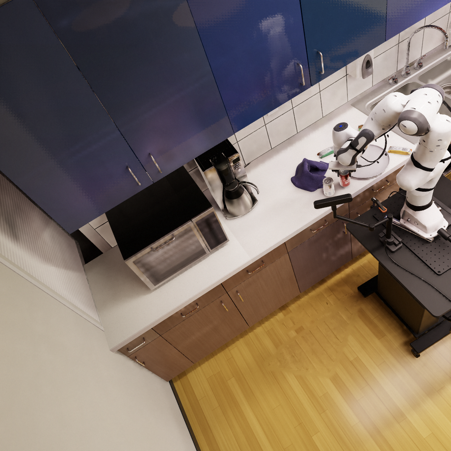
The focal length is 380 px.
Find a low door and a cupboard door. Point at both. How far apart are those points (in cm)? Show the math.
Low door: at (212, 317), depth: about 227.3 cm
Cupboard door: at (260, 34), depth: about 149.9 cm
Gap in the image plane: about 133.2 cm
Depth gap = 227.3 - 149.9 = 77.4 cm
Total distance = sqrt(gap in the image plane^2 + depth gap^2) = sqrt(133.2^2 + 77.4^2) = 154.1 cm
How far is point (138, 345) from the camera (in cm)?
203.9
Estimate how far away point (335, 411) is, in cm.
224.6
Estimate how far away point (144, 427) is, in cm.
178.3
